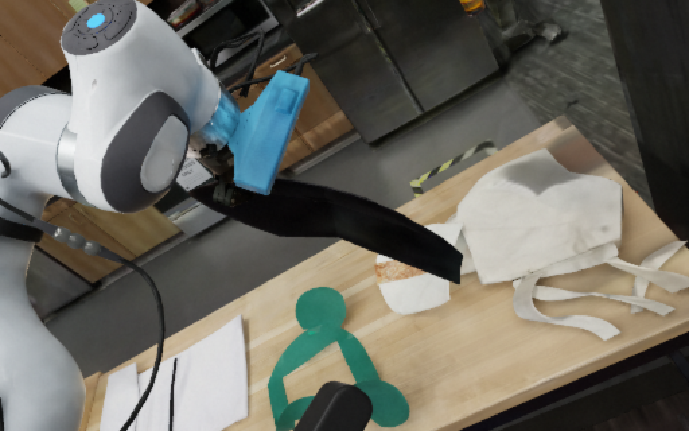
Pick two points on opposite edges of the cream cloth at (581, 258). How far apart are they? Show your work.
True size ≈ 44.0 cm
Endpoints: (476, 182), (659, 315)
Size in the image = √((659 − 476)² + (315 − 182)²) = 226 px
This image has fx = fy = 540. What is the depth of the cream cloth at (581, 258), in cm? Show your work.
Distance from the camera = focal length × true size ÷ size in the image = 540 × 44.0 ÷ 226 = 105.1 cm
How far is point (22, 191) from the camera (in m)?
0.50
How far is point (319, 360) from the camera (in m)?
1.24
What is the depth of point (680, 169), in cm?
142.9
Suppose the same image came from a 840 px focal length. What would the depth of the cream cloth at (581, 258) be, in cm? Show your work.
Distance from the camera = focal length × true size ÷ size in the image = 840 × 44.0 ÷ 226 = 163.5 cm
